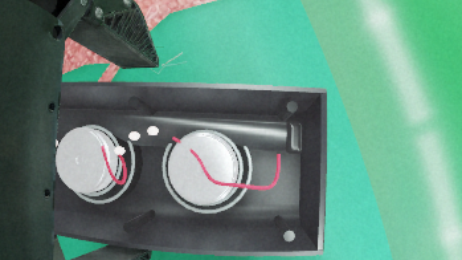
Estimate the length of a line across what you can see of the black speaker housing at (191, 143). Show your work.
Actual size ≈ 9.3 cm
Edge pixels: (188, 253), (193, 82)
Size in the image = √((193 - 188)² + (253 - 82)²) = 171 px
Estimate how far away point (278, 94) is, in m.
0.17
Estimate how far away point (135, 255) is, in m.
0.14
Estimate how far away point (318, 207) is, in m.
0.16
